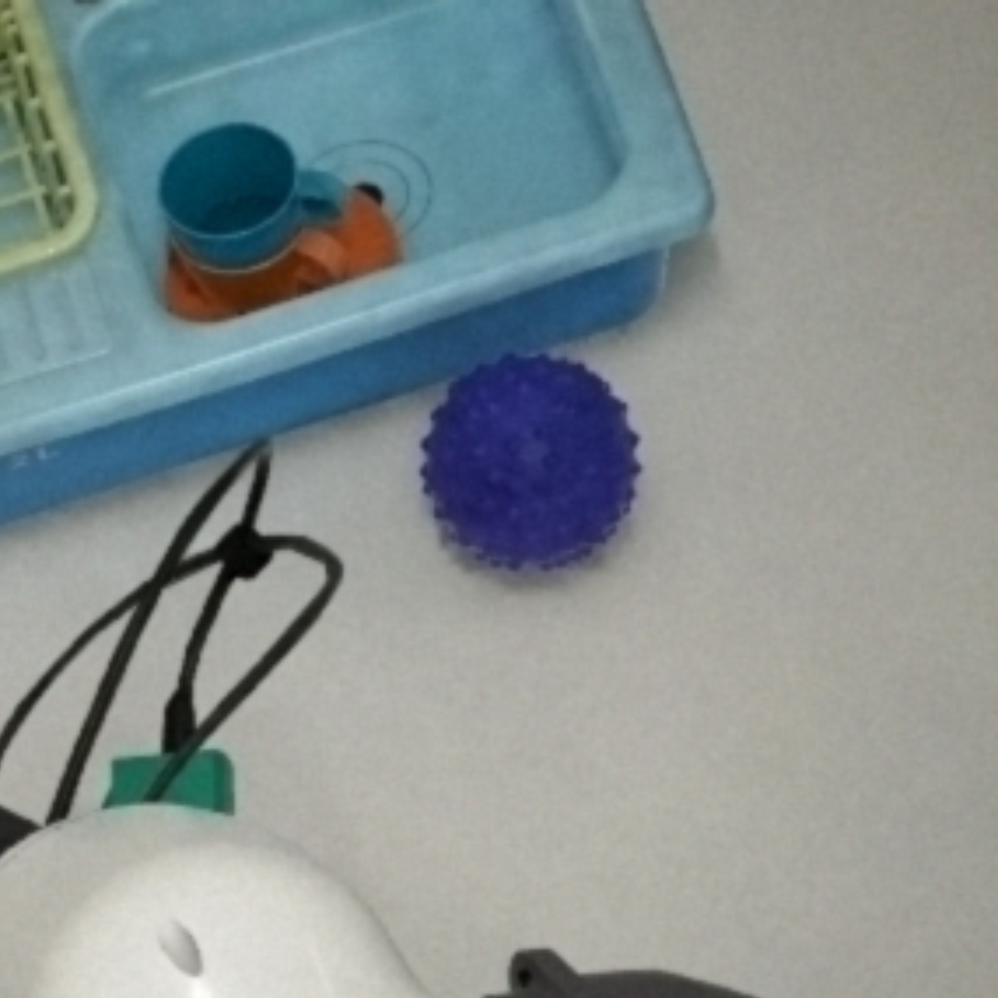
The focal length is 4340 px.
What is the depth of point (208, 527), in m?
1.79
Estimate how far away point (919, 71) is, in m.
1.84
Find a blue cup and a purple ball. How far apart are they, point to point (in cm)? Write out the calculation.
Blue cup: pixel (253, 166), depth ≈ 176.8 cm
Purple ball: pixel (541, 449), depth ≈ 168.2 cm
Difference in the image plane ≈ 16.0 cm
Depth difference = 176.8 - 168.2 = 8.6 cm
Straight-line distance = √(difference in the image plane² + depth difference²) = √(16.0² + 8.6²) = 18.2 cm
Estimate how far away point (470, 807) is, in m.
1.70
